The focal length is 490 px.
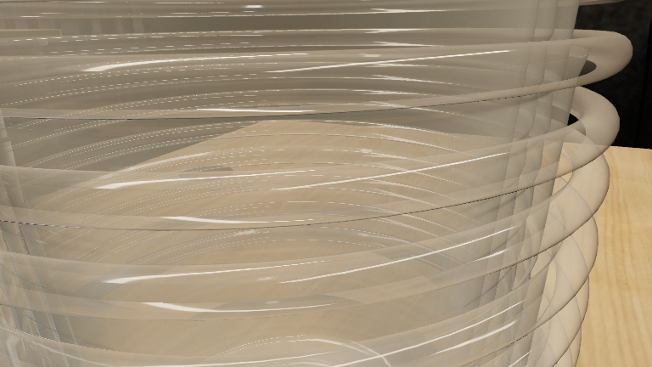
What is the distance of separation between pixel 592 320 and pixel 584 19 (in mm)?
1251

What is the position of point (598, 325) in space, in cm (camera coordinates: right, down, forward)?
(12.3, 6.4, 21.9)

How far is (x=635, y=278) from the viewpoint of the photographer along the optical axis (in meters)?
0.258

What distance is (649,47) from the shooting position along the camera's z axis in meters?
1.005

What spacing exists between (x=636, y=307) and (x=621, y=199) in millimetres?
164

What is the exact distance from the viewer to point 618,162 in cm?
46.2

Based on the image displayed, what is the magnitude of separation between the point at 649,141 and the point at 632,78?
0.163 meters

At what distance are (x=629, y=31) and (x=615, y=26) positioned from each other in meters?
0.034

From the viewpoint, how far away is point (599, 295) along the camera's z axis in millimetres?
243

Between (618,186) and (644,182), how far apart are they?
2.9 cm

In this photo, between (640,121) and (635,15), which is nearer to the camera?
(640,121)

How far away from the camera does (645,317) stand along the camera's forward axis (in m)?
0.225

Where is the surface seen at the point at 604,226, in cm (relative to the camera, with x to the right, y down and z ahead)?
(18.5, 2.8, 32.2)

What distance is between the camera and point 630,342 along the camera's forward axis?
0.207 metres

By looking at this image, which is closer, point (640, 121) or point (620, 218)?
point (620, 218)

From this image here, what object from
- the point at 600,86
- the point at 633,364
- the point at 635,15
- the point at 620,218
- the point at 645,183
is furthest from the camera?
the point at 600,86

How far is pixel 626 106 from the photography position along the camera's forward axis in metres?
1.240

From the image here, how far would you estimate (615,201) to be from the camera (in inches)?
14.36

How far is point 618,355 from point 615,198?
20.8 cm

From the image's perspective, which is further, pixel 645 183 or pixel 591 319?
pixel 645 183

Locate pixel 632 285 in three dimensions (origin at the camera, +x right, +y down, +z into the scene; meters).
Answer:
(0.159, 0.053, 0.252)

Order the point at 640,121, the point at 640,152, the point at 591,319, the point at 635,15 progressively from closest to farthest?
1. the point at 591,319
2. the point at 640,152
3. the point at 640,121
4. the point at 635,15

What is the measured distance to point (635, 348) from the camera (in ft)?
0.668
